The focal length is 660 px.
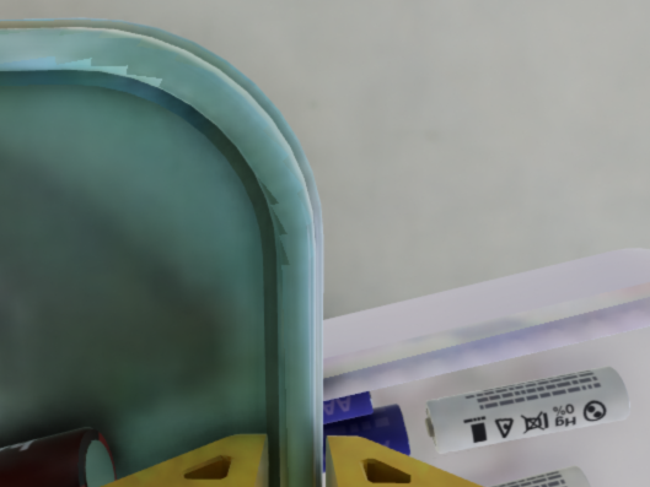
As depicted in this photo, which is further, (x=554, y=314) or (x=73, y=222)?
(x=554, y=314)

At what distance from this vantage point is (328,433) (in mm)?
169

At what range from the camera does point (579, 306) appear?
119 mm

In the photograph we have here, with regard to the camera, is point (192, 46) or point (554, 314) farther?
point (554, 314)

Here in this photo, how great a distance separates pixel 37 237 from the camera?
0.084 m

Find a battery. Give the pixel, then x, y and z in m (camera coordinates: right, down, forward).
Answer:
[495, 421], at (0.042, 0.044, 0.167)

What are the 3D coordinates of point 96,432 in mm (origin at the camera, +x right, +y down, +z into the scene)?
(-31, 26, 89)

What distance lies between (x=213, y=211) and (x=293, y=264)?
0.013 m

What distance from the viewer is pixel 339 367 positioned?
11.7cm

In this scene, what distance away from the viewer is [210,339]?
89 millimetres

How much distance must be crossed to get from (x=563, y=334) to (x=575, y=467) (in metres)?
0.083

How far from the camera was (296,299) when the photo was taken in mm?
82

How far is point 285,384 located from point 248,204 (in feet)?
0.078

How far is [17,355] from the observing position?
88mm

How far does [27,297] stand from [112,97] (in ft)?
0.096

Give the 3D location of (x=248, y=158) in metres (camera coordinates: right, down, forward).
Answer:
(-0.009, -0.010, 0.077)

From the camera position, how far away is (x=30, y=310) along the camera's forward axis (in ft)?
0.283
